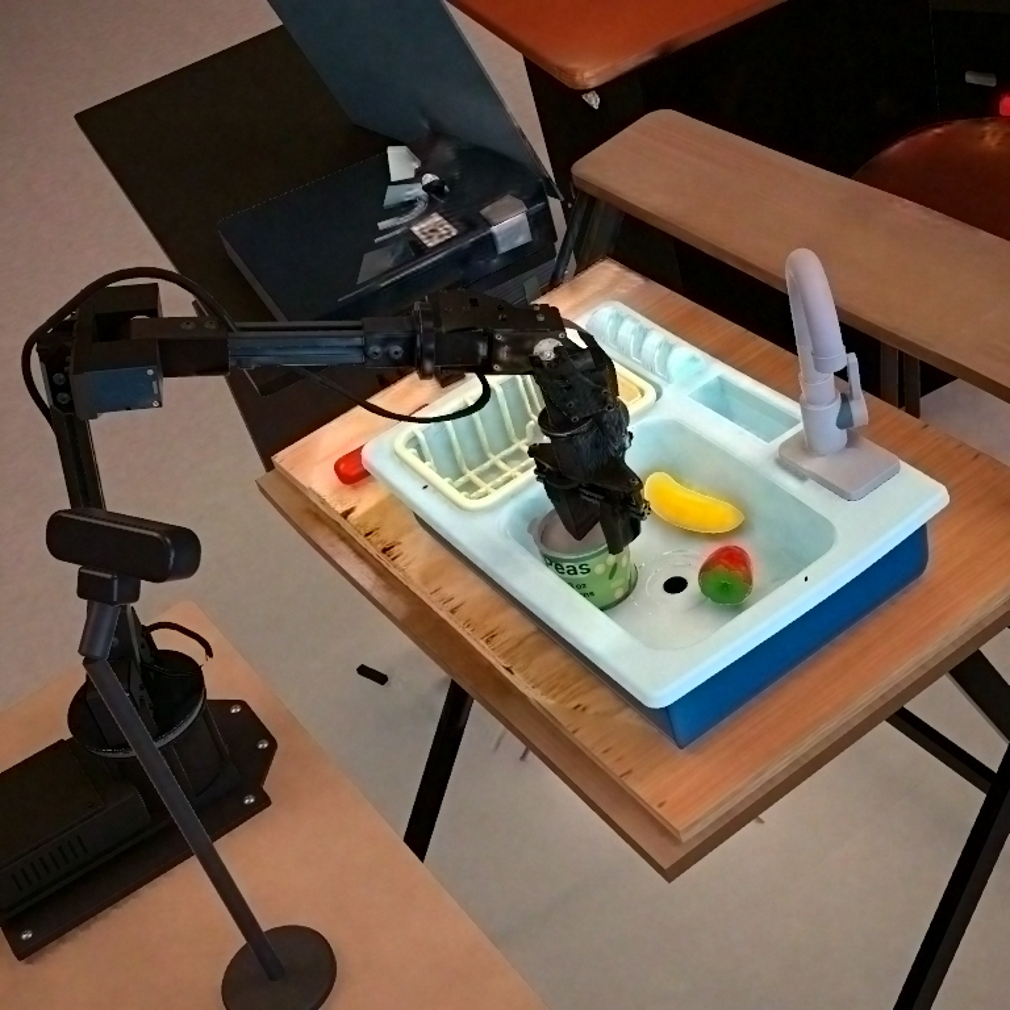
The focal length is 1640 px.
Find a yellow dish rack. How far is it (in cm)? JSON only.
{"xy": [491, 500], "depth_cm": 120.2}
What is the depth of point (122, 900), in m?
1.145
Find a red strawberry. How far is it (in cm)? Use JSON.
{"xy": [737, 566], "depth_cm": 112.5}
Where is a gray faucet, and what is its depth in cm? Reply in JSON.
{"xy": [801, 275], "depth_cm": 101.1}
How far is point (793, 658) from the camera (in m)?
1.105
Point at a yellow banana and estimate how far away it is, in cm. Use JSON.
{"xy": [689, 508], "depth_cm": 120.0}
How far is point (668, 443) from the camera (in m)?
1.248
